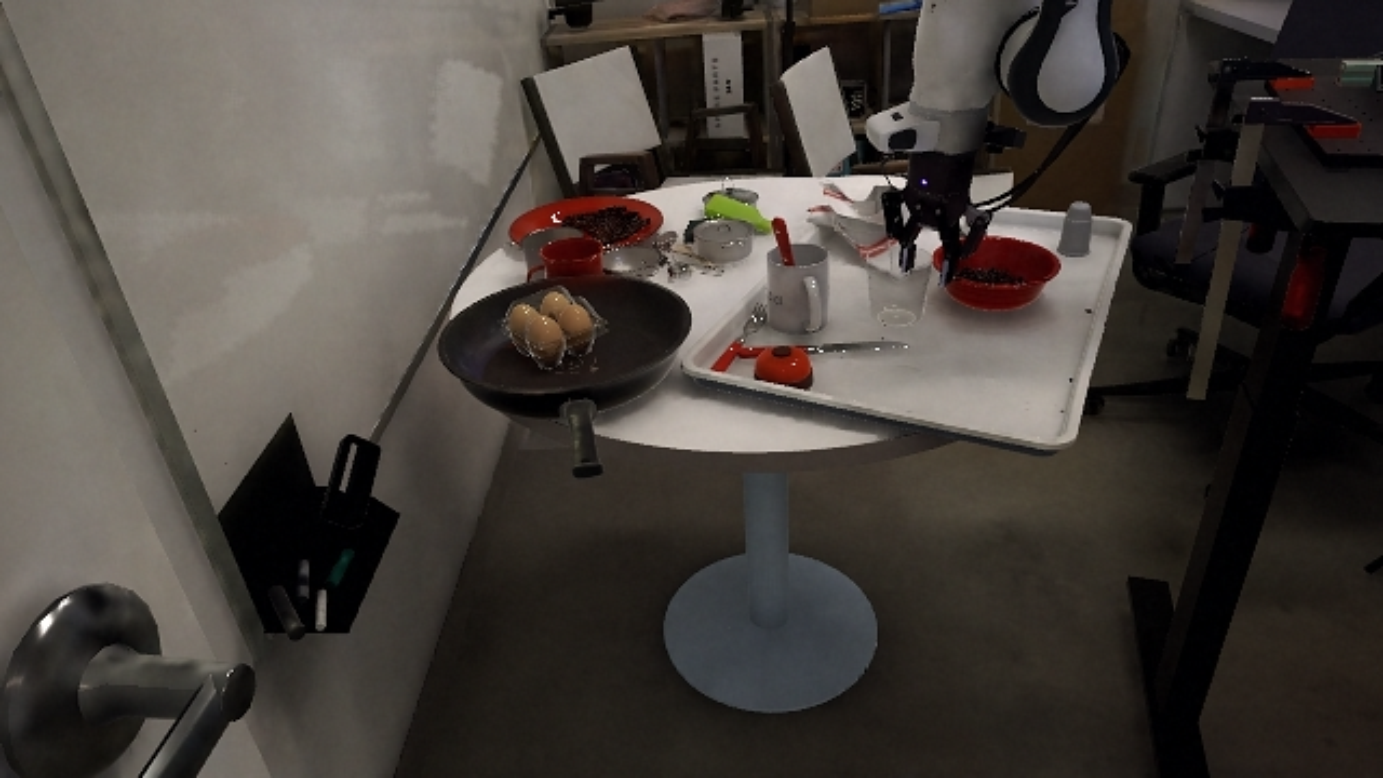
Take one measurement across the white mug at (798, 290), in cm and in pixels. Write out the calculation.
Actual span ≈ 12.6 cm
Endpoints: (798, 242), (798, 334)
Apparent span = 334 - 242 = 92 px
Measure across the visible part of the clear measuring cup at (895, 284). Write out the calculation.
Actual span ≈ 7.2 cm
Endpoints: (869, 280), (926, 290)
Apparent span = √((926 - 869)² + (290 - 280)²) = 58 px
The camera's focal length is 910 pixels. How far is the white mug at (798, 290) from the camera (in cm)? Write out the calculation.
Distance = focal length × actual span / apparent span = 910 × 12.6 / 92 = 124.6 cm
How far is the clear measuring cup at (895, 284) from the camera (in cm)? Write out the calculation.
Distance = focal length × actual span / apparent span = 910 × 7.2 / 58 = 113.0 cm
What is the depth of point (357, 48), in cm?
136.6
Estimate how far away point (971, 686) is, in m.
1.582
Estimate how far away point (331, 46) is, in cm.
127.2
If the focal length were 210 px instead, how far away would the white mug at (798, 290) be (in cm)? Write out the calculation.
Distance = focal length × actual span / apparent span = 210 × 12.6 / 92 = 28.8 cm
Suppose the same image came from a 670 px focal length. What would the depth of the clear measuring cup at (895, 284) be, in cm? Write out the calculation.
Distance = focal length × actual span / apparent span = 670 × 7.2 / 58 = 83.2 cm
